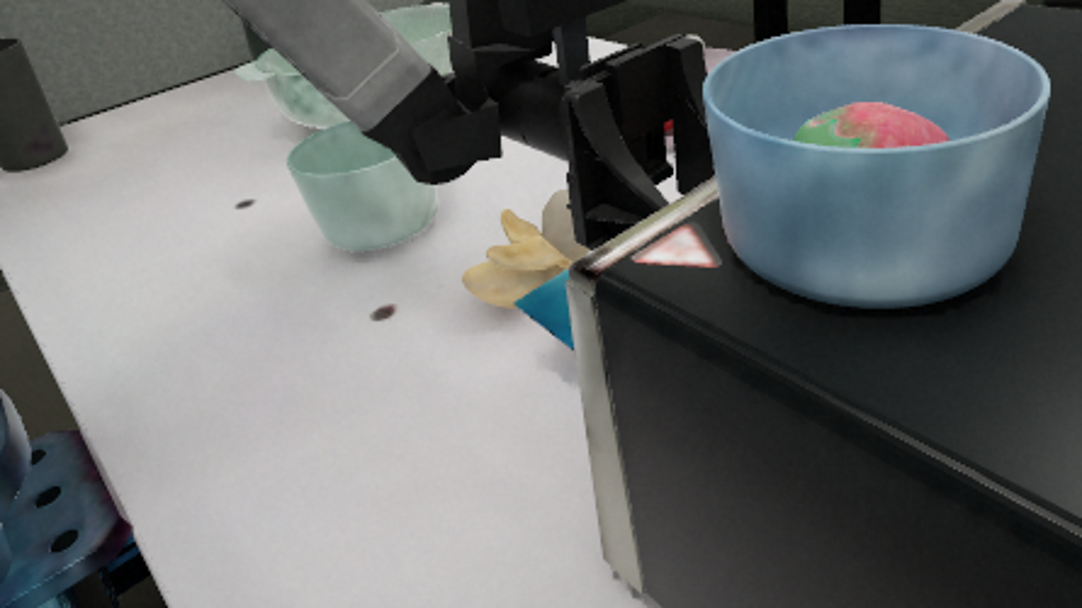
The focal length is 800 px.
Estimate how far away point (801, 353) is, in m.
0.249
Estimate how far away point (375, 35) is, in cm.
45.0
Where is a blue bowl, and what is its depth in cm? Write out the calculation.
Position in the image: (866, 254)
Edges: (714, 166), (1033, 166)
Apparent size = 1033 - 714 = 319 px
Real size ≈ 9.8 cm
Distance = focal length × real size / apparent size = 800 × 9.8 / 319 = 24.6 cm
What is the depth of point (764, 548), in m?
0.286
